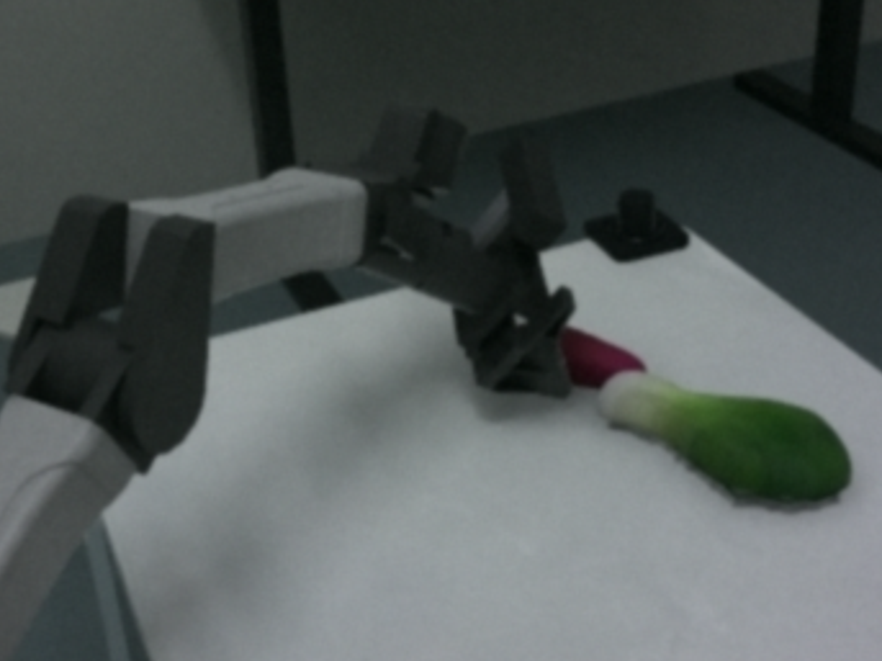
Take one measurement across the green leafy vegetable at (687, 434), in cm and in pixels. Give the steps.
True size: about 17.8 cm
Opposite edges: (599, 415), (850, 469)
Size in pixels = sqrt((850 - 599)^2 + (469 - 415)^2) = 257 px
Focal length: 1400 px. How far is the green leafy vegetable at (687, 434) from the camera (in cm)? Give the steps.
Distance = focal length * true size / size in pixels = 1400 * 17.8 / 257 = 97.0 cm
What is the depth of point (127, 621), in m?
2.004
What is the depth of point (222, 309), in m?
2.742
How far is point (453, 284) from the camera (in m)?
1.000
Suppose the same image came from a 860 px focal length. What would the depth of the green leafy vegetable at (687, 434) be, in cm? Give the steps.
Distance = focal length * true size / size in pixels = 860 * 17.8 / 257 = 59.6 cm
